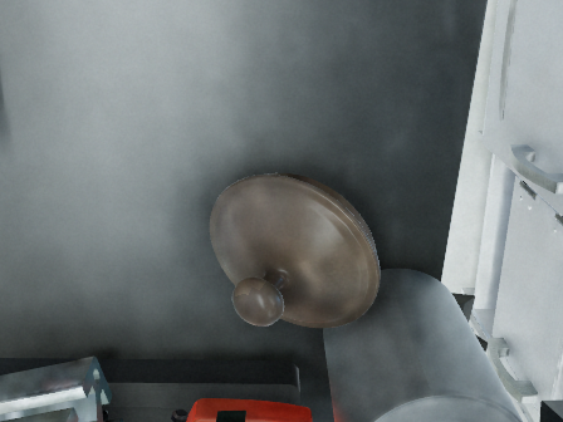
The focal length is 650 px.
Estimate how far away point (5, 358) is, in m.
0.207
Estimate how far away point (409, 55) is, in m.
0.167
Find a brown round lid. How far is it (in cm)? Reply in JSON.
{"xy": [288, 217], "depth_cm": 15.8}
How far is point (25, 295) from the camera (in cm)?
19.8
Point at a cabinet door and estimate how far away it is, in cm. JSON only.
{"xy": [543, 273], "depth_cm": 68.4}
